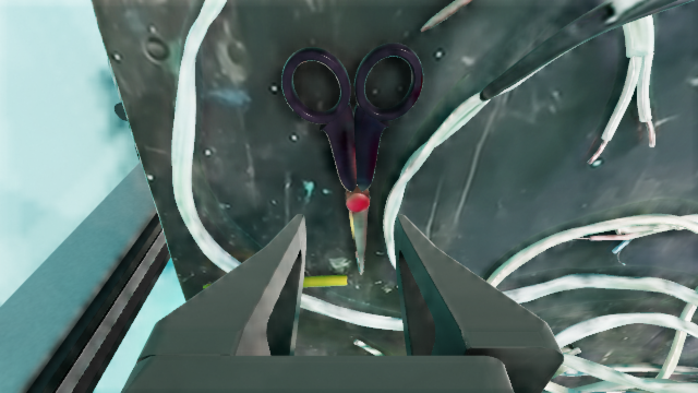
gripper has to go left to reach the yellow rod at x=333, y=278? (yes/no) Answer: Yes
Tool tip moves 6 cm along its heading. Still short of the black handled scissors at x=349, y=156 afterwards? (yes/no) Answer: No
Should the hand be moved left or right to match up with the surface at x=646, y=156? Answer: Right
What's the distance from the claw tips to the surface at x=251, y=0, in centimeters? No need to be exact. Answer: Roughly 10 cm
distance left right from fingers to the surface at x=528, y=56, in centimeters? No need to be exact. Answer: 7 cm right
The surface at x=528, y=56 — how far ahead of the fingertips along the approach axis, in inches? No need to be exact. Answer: Roughly 1 in
